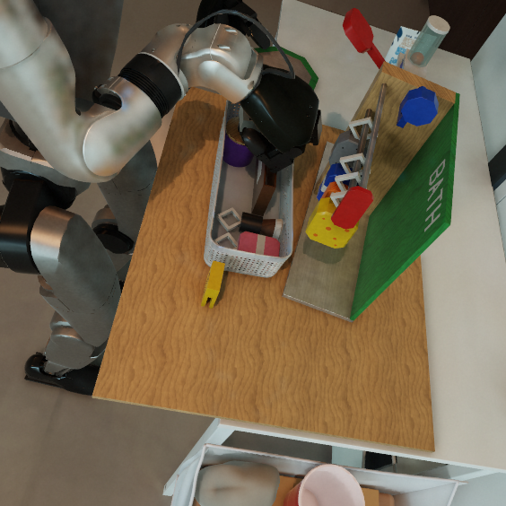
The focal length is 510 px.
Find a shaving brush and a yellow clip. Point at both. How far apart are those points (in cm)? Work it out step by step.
Shaving brush: at (248, 220), depth ≈ 63.3 cm
Yellow clip: at (213, 274), depth ≈ 56.1 cm
Offset in the image plane ≈ 7.3 cm
Depth offset = 63.3 − 56.1 = 7.2 cm
Straight-line distance = √(offset in the image plane² + depth offset²) = √(7.3² + 7.2²) = 10.3 cm
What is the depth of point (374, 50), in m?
0.54
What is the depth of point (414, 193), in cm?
56.4
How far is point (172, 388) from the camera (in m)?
0.53
